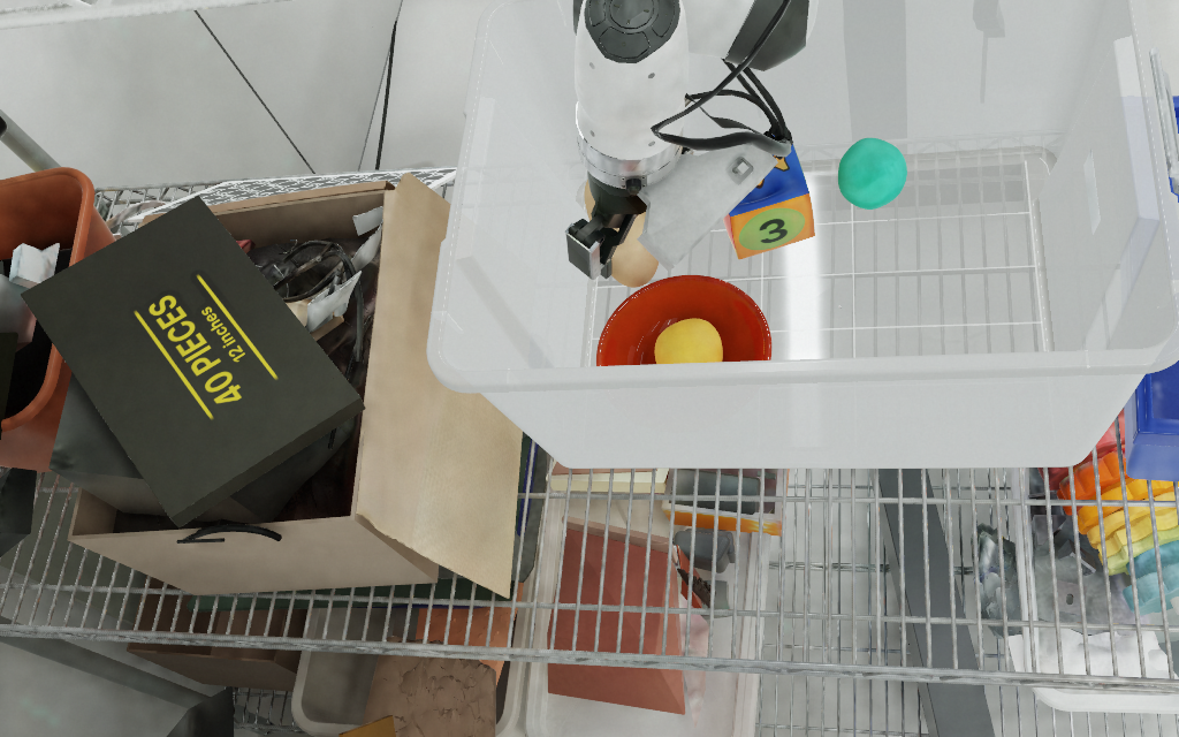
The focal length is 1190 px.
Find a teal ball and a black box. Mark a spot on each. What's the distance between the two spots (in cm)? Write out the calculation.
Teal ball: at (874, 171), depth ~ 111.3 cm
Black box: at (214, 377), depth ~ 93.9 cm
Difference in the image plane ~ 59.6 cm
Depth difference = 111.3 - 93.9 = 17.4 cm
Distance = sqrt(difference in the image plane**2 + depth difference**2) = sqrt(59.6**2 + 17.4**2) = 62.1 cm
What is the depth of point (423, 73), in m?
2.375
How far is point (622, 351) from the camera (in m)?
1.123
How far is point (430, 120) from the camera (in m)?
2.314
